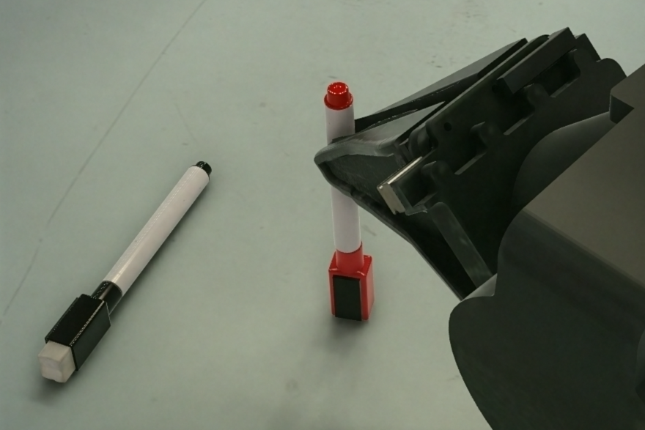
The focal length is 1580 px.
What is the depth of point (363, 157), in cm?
48.5
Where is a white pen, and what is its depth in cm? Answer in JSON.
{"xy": [172, 201], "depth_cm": 59.3}
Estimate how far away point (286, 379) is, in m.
0.543
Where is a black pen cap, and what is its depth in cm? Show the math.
Position in the image: (72, 338)
Endpoints: (44, 377), (112, 283)
Size in pixels = sqrt((112 - 44)**2 + (377 - 283)**2) = 116 px
Actual size ~ 4.2 cm
Depth = focal length * actual size / size in pixels = 1580 * 4.2 / 116 = 57.2 cm
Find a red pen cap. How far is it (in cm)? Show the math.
Position in the image: (358, 270)
Endpoints: (329, 282), (372, 279)
Size in pixels = sqrt((372 - 329)**2 + (282 - 279)**2) = 43 px
Actual size ~ 1.6 cm
Depth = focal length * actual size / size in pixels = 1580 * 1.6 / 43 = 58.8 cm
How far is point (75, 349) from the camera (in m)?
0.541
